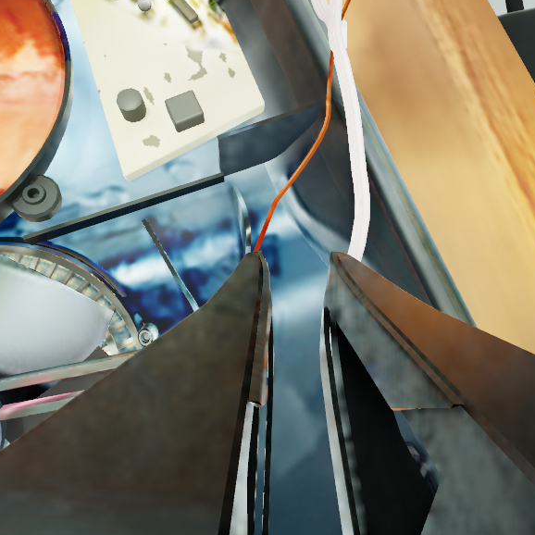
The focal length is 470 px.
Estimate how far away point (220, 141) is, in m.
0.163
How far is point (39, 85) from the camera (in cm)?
17.2
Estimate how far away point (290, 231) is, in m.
0.182
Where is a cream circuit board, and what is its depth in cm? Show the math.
Pixel: (187, 55)
Edge pixels: (92, 72), (225, 13)
Size in pixels = sqrt((225 - 92)^2 + (72 - 13)^2) = 145 px
Real size ≈ 6.2 cm
Distance from the camera = focal length * real size / size in pixels = 470 * 6.2 / 145 = 20.1 cm
